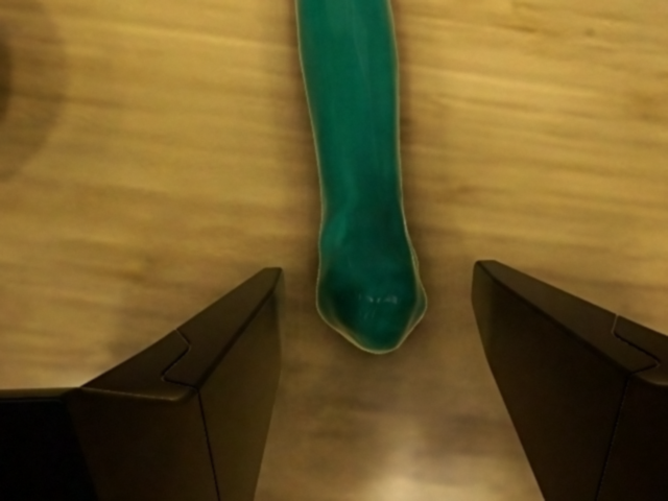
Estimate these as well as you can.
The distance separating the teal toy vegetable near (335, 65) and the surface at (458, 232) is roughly 2 in.
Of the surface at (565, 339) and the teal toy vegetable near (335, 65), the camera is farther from the teal toy vegetable near (335, 65).
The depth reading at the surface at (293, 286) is 5 in.
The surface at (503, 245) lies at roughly 5 in from the camera.
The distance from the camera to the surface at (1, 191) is 5 in.
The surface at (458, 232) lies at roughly 5 in from the camera.
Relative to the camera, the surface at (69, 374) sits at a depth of 5 in.
